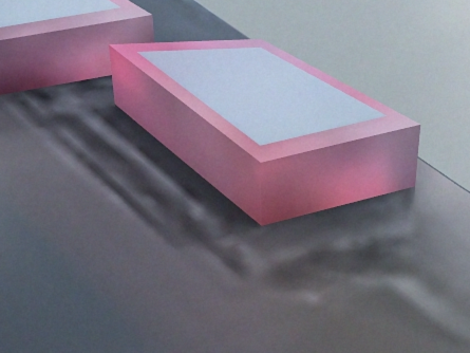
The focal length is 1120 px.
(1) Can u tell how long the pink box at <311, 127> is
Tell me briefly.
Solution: The physical length of the pink box at <311, 127> comes to roughly 125 mm.
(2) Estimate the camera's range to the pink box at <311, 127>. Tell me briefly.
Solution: Looking through the camera, the pink box at <311, 127> is about 412 mm away.
